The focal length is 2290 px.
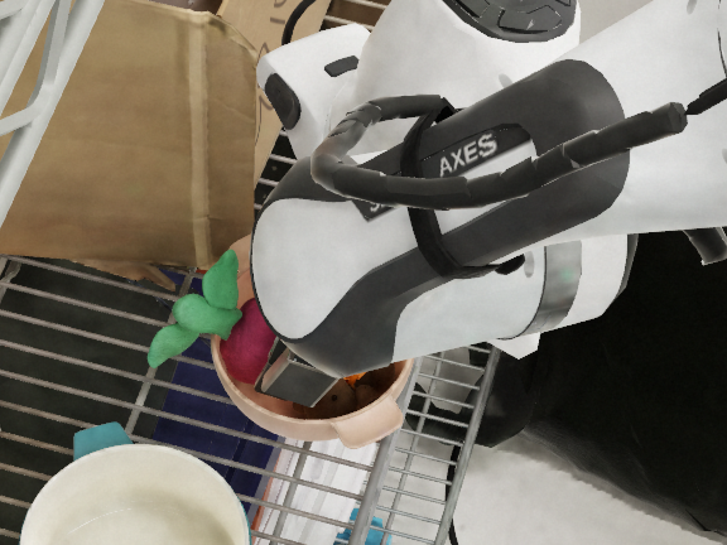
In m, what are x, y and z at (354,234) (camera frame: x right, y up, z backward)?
(-0.004, 0.016, -0.973)

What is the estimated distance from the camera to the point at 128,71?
4.219ft

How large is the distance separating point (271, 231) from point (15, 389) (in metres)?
0.783

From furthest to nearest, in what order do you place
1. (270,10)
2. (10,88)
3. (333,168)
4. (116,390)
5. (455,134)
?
(116,390) → (270,10) → (455,134) → (333,168) → (10,88)

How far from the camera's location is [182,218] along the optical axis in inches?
53.91

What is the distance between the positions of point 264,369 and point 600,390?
794 millimetres

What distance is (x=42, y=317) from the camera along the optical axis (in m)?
1.792

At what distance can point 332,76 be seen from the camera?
1173 mm

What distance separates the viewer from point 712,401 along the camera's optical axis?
78.76 inches

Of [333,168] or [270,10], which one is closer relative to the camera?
[333,168]

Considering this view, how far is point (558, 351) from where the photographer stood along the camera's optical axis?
2037 millimetres

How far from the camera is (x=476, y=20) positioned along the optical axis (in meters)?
1.027

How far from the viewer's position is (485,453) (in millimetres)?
2187

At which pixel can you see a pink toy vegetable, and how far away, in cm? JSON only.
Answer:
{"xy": [237, 355], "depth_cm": 132.1}

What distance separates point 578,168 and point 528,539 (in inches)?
55.69

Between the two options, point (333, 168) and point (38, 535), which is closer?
point (333, 168)

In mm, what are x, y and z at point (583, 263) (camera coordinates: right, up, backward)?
(100, 4, -1039)

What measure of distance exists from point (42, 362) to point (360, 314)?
2.713 ft
